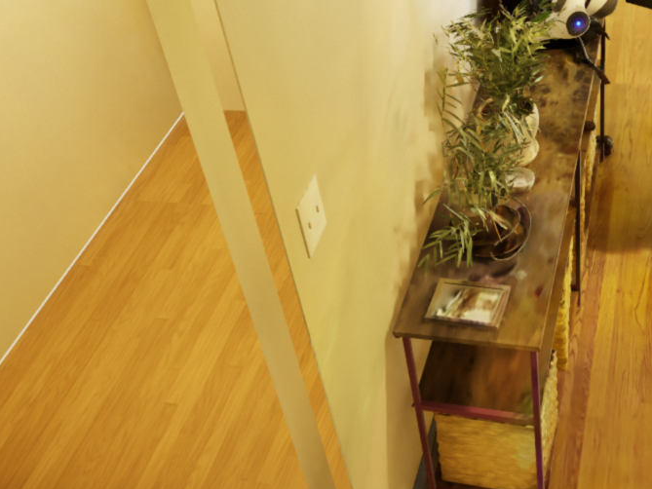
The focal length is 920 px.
1. Give the depth of the small potted plant at (469, 218) relative to the camera. Tell me briefly.
Depth: 2.38 metres.
2. What is the depth value of the point at (456, 470)? Tell me briefly.
2.65 metres, roughly.
3. If you stretched a string from the point at (242, 198) straight to the small potted plant at (469, 218), how long would it be? Tell me briefly.
I'd say 0.83 metres.
4. Depth check: which is nearer the camera, the point at (401, 409) or the point at (642, 267)? Tell me briefly.
The point at (401, 409) is closest.
5. Which one's further back, the point at (431, 62) or the point at (235, 192)? Tell me briefly.
The point at (431, 62).
